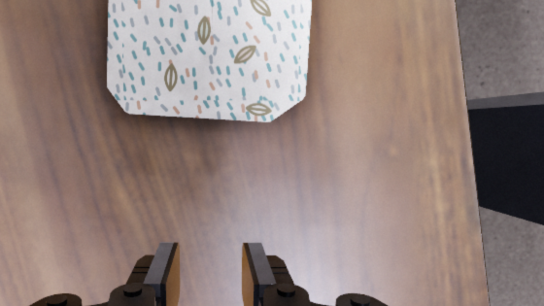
In the end effector frame, what up/down move lines me up with pixel [250, 220], in cm? Leave out the unit. Positive means up. Answer: 0.1
the move, not forward, that aims the claw at the white patterned slab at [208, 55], in cm? Leave out the unit. Count left and up as positive. Answer: [0.1, 8.0]
How far does the camera sit from the white patterned slab, in cm? Leave out the unit. Answer: 19.0
Does the end effector need a leftward or rightward shift to align with pixel [250, 220]? Answer: right
